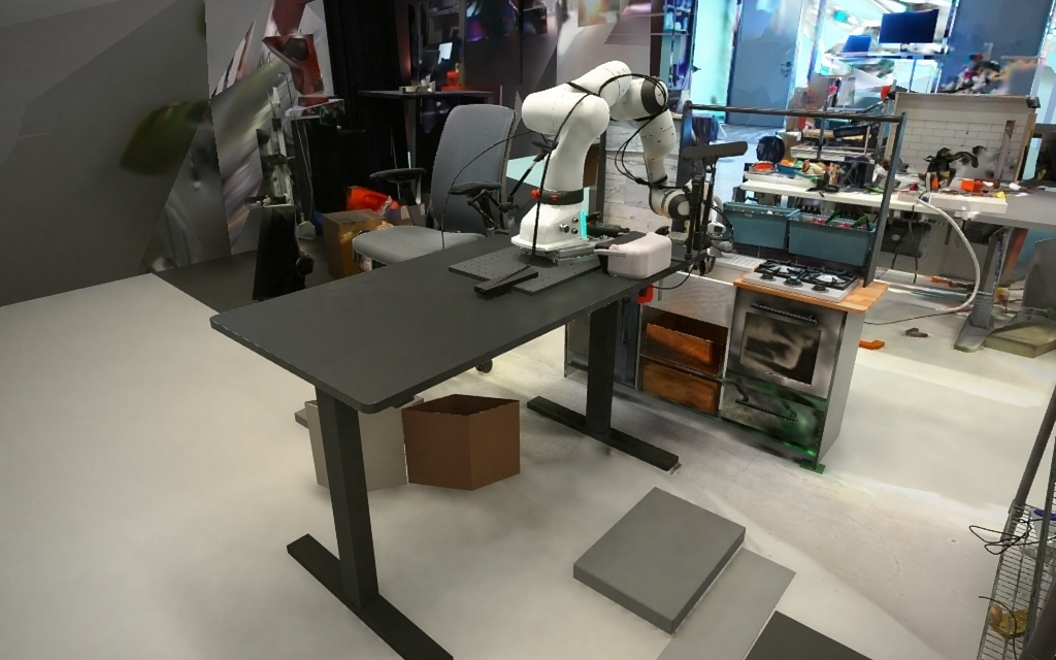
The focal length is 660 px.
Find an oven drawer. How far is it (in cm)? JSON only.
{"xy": [761, 405], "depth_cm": 219.9}
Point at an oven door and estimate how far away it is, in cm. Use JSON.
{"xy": [800, 328], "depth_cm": 204.2}
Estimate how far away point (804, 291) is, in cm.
198.6
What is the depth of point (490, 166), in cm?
272.1
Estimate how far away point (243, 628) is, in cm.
158.0
